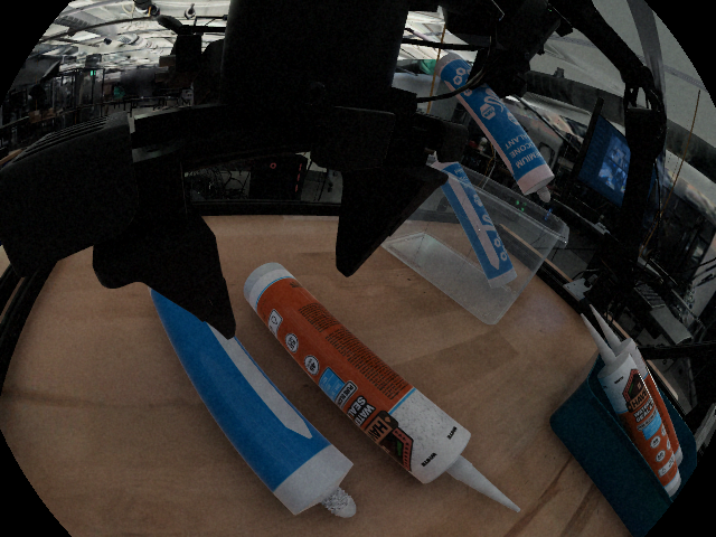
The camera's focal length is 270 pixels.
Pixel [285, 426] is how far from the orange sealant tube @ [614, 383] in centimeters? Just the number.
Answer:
31.6
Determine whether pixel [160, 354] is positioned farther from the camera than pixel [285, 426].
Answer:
yes
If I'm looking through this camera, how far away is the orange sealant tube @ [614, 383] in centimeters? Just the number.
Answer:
17.4
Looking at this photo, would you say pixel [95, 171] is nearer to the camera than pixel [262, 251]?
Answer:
yes
